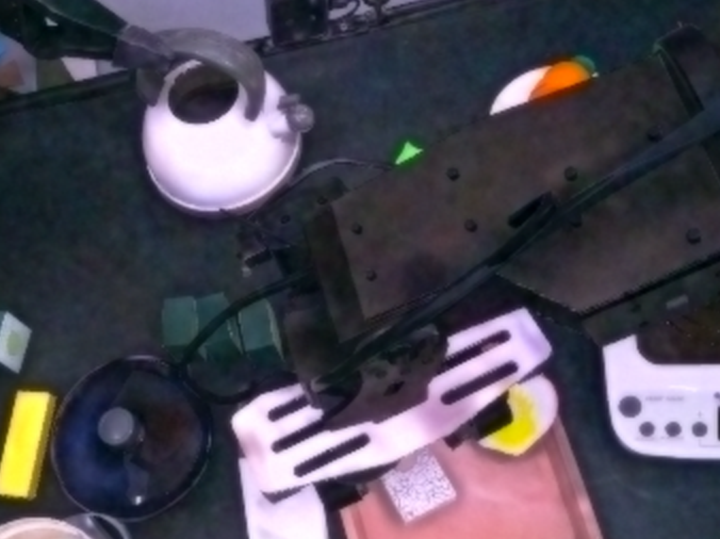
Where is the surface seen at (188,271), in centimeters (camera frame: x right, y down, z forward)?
(-13.4, 0.3, 55.3)

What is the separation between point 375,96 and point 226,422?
28.7 cm

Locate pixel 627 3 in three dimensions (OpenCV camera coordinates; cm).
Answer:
(20.2, -20.0, 63.3)

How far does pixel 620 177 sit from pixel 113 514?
0.405 metres

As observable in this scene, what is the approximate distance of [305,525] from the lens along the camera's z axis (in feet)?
1.497

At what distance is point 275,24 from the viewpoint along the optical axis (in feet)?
1.984

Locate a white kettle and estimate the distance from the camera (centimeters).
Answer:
[207,103], 61.9 centimeters

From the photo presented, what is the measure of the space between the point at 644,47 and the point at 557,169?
45.9 cm

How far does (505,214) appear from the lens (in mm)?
207

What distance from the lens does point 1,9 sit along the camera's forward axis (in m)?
0.379

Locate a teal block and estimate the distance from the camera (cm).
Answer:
(252, 331), 48.6 cm

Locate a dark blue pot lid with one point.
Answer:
[120, 456]

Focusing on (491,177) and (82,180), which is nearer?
(491,177)

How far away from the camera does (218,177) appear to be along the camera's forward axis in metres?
0.536

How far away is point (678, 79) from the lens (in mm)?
200

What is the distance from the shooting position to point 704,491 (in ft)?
1.510

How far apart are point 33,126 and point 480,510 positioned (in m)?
0.484

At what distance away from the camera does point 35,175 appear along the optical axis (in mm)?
603
